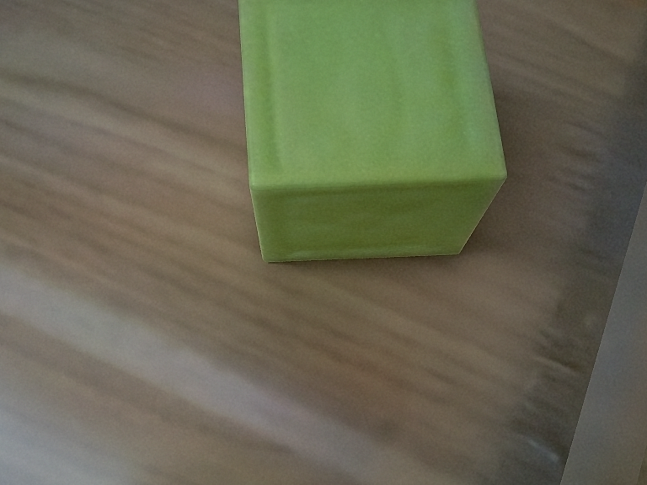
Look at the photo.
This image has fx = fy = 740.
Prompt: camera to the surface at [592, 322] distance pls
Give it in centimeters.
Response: The camera is 20.8 cm from the surface at [592, 322].

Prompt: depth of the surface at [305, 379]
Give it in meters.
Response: Its depth is about 0.201 m.

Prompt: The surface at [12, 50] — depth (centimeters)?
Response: Close to 23.0 cm.

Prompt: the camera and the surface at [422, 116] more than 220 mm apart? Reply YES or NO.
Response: NO

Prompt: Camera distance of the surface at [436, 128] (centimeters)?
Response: 16.5 cm, roughly.

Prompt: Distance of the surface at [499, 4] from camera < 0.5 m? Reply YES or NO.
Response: YES

